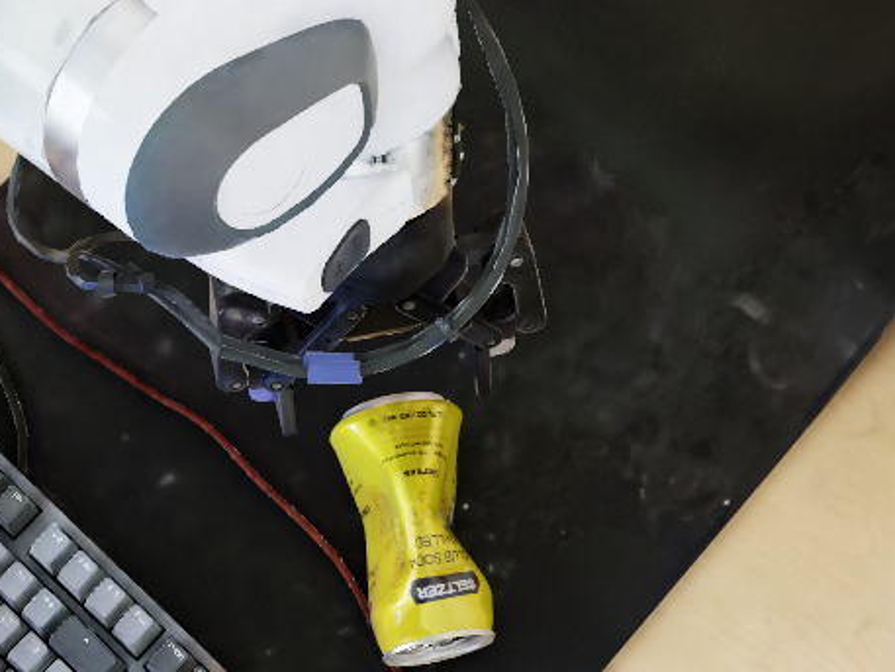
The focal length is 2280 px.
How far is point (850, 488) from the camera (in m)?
1.130
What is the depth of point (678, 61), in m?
1.218
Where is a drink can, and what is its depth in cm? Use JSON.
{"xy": [433, 569], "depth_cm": 104.3}
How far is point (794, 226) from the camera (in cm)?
117.5
